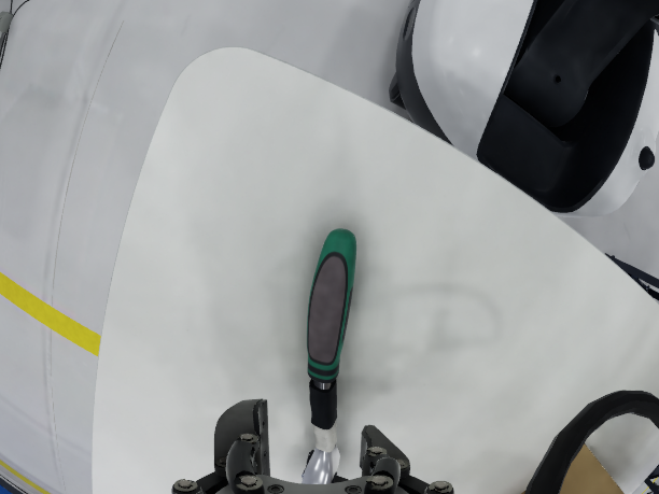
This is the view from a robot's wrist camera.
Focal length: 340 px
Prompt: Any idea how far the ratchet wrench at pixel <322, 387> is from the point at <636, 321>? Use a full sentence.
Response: The actual distance between the ratchet wrench at pixel <322, 387> and the point at <636, 321> is close to 29.8 centimetres.

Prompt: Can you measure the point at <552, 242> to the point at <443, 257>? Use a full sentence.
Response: The actual distance between the point at <552, 242> and the point at <443, 257> is close to 8.3 centimetres.

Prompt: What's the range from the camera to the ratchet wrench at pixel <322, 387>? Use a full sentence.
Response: The image puts the ratchet wrench at pixel <322, 387> at a depth of 18.3 centimetres.

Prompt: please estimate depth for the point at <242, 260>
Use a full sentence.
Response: From the viewpoint of this photo, the point at <242, 260> is 17.9 centimetres away.

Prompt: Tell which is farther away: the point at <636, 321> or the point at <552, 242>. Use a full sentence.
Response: Seen from the camera, of the point at <636, 321> and the point at <552, 242> the further one is the point at <636, 321>.

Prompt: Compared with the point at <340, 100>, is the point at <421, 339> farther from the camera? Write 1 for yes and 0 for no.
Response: 1

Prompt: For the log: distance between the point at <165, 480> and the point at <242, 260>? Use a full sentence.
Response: From the point at <165, 480> to the point at <242, 260> it is 23.5 centimetres.

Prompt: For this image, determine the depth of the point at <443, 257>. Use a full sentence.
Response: The distance between the lens and the point at <443, 257> is 18.7 centimetres.

